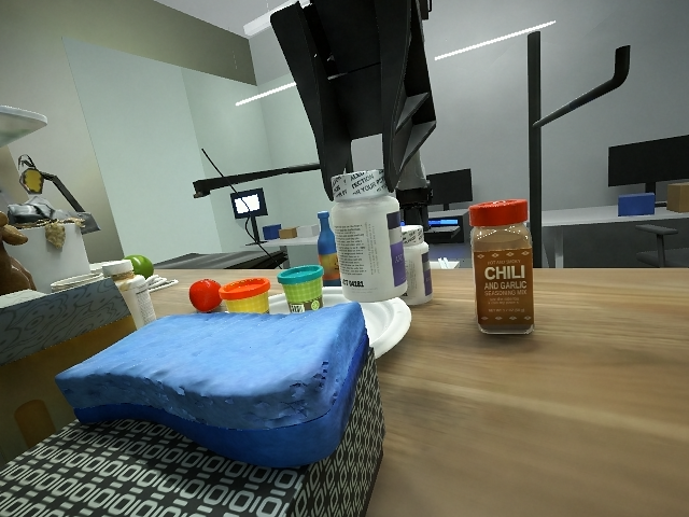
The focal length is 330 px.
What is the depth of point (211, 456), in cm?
10.4
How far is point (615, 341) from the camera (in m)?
0.24
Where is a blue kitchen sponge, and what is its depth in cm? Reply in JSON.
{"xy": [276, 383], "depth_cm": 9.2}
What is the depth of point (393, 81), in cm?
19.8
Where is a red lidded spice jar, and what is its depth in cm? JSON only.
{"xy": [506, 253], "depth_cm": 25.7}
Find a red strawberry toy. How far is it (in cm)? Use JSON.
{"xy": [205, 297], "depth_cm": 43.8}
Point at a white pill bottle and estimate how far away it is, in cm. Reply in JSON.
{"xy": [379, 222], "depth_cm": 20.4}
